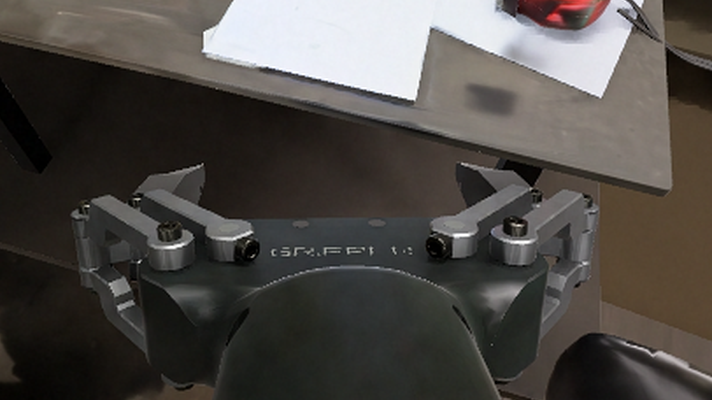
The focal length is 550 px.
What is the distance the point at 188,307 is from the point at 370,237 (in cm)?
4.8

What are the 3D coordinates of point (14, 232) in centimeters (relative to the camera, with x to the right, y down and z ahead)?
(-70.1, 6.7, 109.7)

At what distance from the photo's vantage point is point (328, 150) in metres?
1.253

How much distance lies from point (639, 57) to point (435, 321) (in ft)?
1.633

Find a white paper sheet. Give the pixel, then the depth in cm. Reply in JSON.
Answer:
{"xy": [339, 35], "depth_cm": 49.0}

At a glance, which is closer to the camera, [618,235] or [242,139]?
[242,139]

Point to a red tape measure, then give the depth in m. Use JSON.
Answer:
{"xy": [570, 4], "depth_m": 0.483}

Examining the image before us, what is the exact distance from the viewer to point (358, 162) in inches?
48.80

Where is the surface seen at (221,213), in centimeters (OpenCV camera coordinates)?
(-28.4, 2.7, 114.9)

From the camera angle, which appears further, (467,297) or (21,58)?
(21,58)

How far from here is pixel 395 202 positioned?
3.897 feet

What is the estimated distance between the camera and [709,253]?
1.512m

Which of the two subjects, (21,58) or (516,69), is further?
(21,58)

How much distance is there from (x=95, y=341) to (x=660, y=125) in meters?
1.202

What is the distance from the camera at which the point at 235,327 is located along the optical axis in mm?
103

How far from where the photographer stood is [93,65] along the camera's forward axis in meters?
1.358

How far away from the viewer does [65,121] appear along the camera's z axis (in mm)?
1256

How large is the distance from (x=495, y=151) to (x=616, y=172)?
89mm

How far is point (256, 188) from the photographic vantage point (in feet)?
3.894
